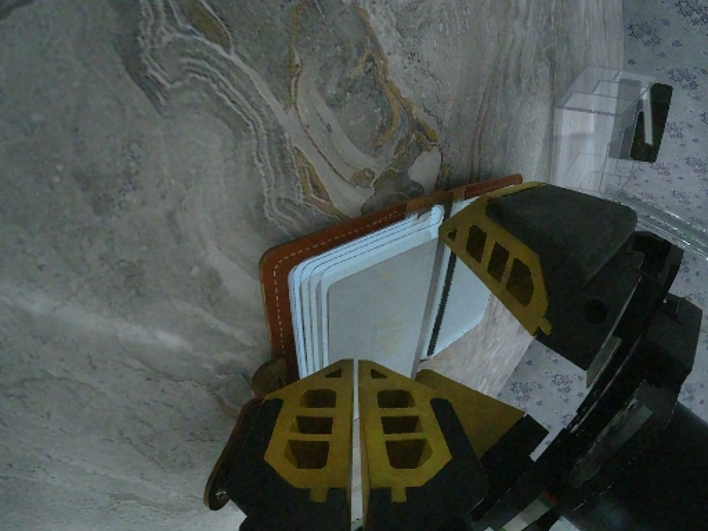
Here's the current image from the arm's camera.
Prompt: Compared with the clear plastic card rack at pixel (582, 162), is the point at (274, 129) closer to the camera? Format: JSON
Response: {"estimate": true}

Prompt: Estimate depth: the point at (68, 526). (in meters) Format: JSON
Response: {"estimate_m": 0.074}

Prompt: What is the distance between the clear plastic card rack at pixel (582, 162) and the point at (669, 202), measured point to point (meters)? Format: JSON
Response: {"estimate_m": 0.570}

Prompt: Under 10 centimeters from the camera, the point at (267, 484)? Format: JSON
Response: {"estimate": true}

